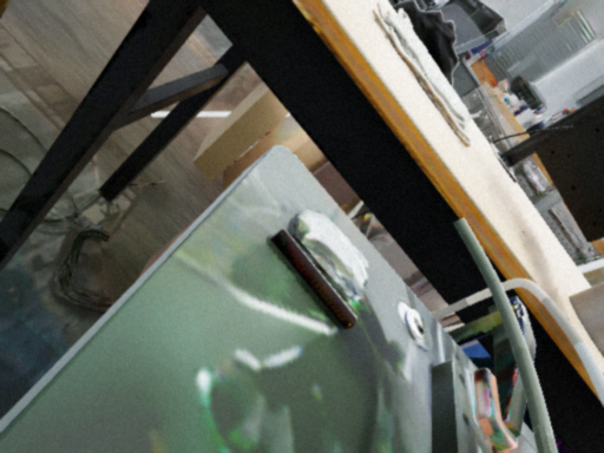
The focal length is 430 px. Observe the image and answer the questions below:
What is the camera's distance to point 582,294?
0.52 m

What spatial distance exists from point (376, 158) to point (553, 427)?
424mm

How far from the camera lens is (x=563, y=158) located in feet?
1.70

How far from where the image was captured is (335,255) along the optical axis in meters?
0.20

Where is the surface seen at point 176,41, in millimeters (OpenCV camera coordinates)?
(-130, -191, 440)

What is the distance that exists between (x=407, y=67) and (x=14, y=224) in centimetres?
58.7

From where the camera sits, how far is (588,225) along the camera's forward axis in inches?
20.18

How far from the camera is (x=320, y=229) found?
203mm

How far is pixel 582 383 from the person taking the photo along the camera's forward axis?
1.652 ft

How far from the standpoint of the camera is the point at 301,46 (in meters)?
0.40

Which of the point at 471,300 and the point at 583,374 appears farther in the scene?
the point at 583,374

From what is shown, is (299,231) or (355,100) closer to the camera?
(299,231)

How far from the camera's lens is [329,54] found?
39.8 centimetres

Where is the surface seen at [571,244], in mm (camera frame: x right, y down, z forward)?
(980, 67, 1548)

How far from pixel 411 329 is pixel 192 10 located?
0.35 metres

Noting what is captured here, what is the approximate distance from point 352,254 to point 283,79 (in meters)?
0.27

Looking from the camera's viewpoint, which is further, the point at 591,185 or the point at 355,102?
the point at 591,185
